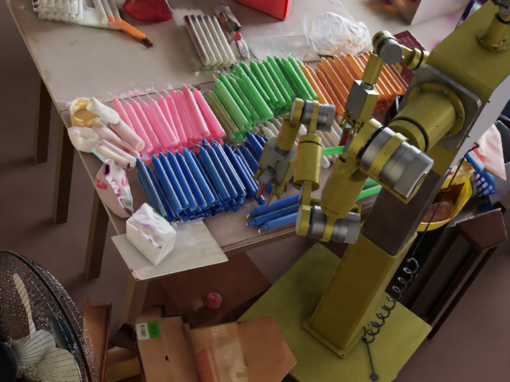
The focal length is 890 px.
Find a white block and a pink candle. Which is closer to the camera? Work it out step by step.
White block: pixel (156, 235), depth ≈ 236.6 cm
Pink candle: pixel (196, 94), depth ≈ 277.4 cm
Compare the depths: 236.6 < 277.4
Closer to the camera: white block
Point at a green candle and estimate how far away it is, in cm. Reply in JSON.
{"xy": [265, 75], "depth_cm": 290.3}
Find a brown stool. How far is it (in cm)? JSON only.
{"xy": [491, 229], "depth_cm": 290.9}
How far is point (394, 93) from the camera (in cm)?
293.4
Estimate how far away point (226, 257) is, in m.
2.465
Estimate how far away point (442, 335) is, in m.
3.391
